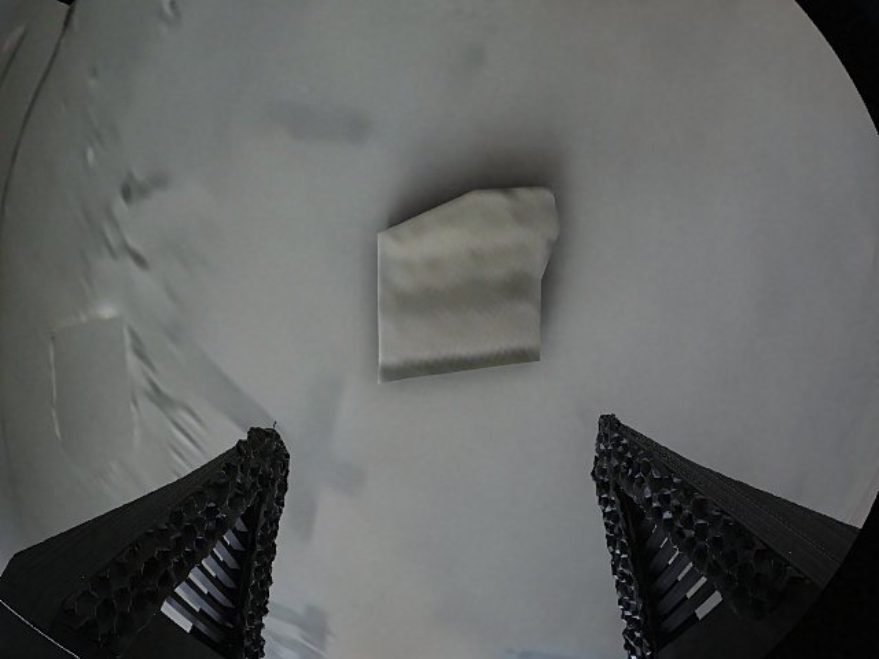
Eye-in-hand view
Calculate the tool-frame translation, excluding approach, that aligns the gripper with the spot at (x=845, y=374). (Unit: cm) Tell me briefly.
Shift 27.3cm right and 2.6cm down.

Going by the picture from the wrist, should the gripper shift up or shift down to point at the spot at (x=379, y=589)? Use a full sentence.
The gripper, to aim squarely at the spot at (x=379, y=589), must move in the image down.

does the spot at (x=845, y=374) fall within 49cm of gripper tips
Yes

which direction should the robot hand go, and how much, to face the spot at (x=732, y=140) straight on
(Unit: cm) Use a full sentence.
To center the spot at (x=732, y=140) on the tool axis, the gripper moves 14.9cm right and 9.2cm up.

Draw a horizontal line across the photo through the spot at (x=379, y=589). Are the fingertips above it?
Yes.

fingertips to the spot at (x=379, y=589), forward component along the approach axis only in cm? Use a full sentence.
The approach depth from the fingertips to the spot at (x=379, y=589) is about 0.8cm.

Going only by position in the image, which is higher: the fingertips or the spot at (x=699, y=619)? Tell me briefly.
In the image, the fingertips appear higher than the spot at (x=699, y=619).

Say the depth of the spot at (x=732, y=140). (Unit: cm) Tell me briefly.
The spot at (x=732, y=140) appears at a camera distance of 14.1cm.

